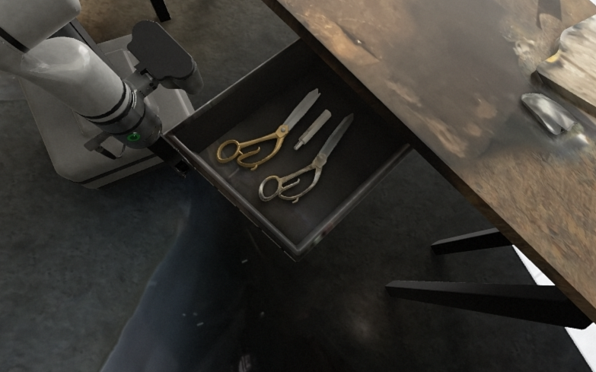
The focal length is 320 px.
**distance camera the large shears located at (314, 95)
A: 720mm B: 333mm C: 1559mm**
A

**Okay, pixel (199, 136) versus pixel (58, 170): which one's closer to the camera?
A: pixel (58, 170) B: pixel (199, 136)**
B

**How far apart, point to point, are the beige slab located at (585, 50) and the large shears located at (314, 95)?
A: 567mm B: 287mm**
A

**Report the depth value at the beige slab located at (585, 50).
A: 2957mm B: 1351mm C: 617mm**
C

**How far does pixel (288, 134) lie from the point of view of this shot?
A: 1348mm B: 701mm**
B

**Depth to pixel (16, 26), please.
A: 181mm B: 355mm C: 253mm D: 498mm**
C

